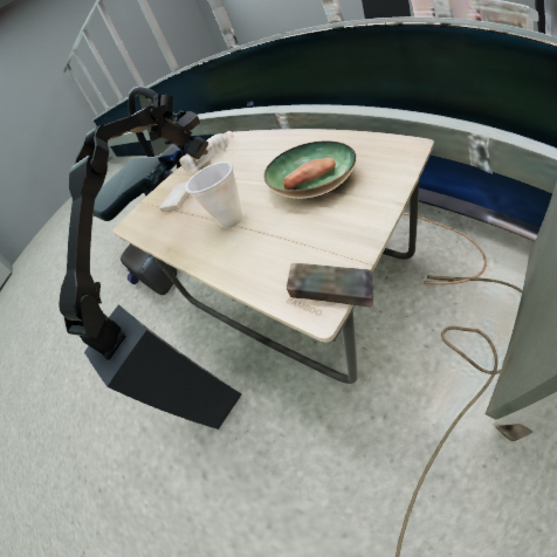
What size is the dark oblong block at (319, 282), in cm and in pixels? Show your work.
Actual span ≈ 12.3 cm
Endpoints: (287, 279), (371, 288)
Span in pixels = √((371 − 287)² + (288 − 279)²) = 84 px
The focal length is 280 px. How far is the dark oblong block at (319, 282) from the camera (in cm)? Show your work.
Depth = focal length × actual span / span in pixels = 280 × 12.3 / 84 = 41.0 cm
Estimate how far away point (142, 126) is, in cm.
54.8
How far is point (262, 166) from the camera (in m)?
0.711
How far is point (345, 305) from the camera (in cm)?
38.6
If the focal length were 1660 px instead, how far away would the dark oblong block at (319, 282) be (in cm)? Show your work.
Depth = focal length × actual span / span in pixels = 1660 × 12.3 / 84 = 243.1 cm
